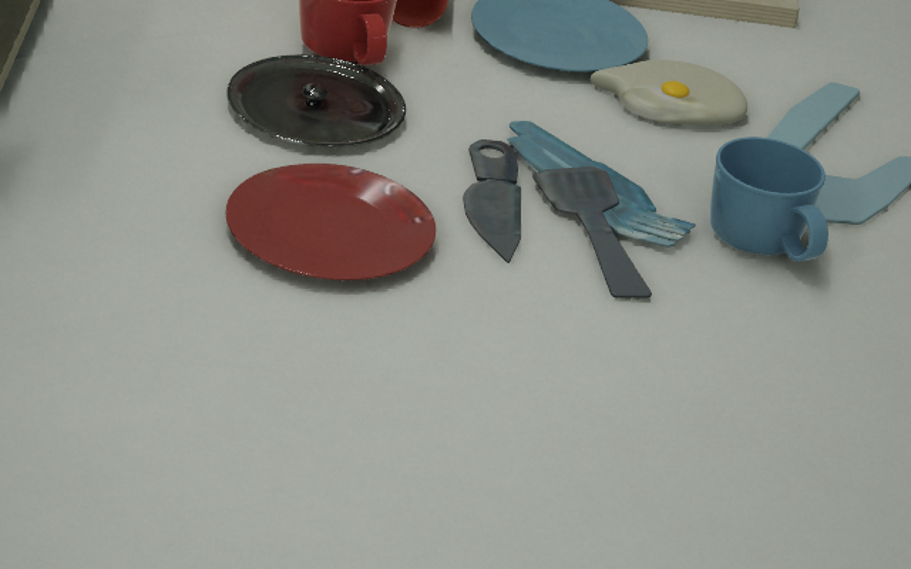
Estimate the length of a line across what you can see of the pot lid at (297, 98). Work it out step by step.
Actual size ≈ 9.8 cm
Edges: (226, 90), (405, 112)
Size in pixels = √((405 − 226)² + (112 − 90)²) = 180 px
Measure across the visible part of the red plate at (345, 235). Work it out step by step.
Actual size ≈ 10.5 cm
Edges: (226, 221), (435, 221)
Size in pixels = 435 − 226 = 209 px
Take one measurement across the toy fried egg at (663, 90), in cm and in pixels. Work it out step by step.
Actual size ≈ 8.6 cm
Edges: (593, 84), (745, 98)
Size in pixels = √((745 − 593)² + (98 − 84)²) = 153 px
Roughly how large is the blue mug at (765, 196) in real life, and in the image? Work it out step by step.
Actual size ≈ 5.3 cm
Edges: (712, 189), (815, 204)
Size in pixels = √((815 − 712)² + (204 − 189)²) = 104 px
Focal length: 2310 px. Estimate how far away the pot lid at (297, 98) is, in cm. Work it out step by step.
Distance from the camera = focal length × actual size ÷ size in pixels = 2310 × 9.8 ÷ 180 = 125.8 cm
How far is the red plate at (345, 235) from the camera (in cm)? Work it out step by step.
Distance from the camera = focal length × actual size ÷ size in pixels = 2310 × 10.5 ÷ 209 = 116.1 cm
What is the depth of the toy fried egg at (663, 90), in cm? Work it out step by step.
Distance from the camera = focal length × actual size ÷ size in pixels = 2310 × 8.6 ÷ 153 = 129.8 cm
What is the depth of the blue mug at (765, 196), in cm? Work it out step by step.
Distance from the camera = focal length × actual size ÷ size in pixels = 2310 × 5.3 ÷ 104 = 117.7 cm
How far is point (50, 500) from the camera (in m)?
0.961
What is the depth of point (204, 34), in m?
1.311
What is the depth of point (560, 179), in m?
1.219
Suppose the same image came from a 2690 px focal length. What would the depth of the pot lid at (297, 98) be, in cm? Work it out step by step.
Distance from the camera = focal length × actual size ÷ size in pixels = 2690 × 9.8 ÷ 180 = 146.5 cm
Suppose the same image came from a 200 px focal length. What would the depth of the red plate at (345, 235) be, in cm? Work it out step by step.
Distance from the camera = focal length × actual size ÷ size in pixels = 200 × 10.5 ÷ 209 = 10.0 cm
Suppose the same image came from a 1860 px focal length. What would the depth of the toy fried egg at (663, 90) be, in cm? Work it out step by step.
Distance from the camera = focal length × actual size ÷ size in pixels = 1860 × 8.6 ÷ 153 = 104.5 cm
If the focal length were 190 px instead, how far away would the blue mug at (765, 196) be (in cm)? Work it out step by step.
Distance from the camera = focal length × actual size ÷ size in pixels = 190 × 5.3 ÷ 104 = 9.7 cm
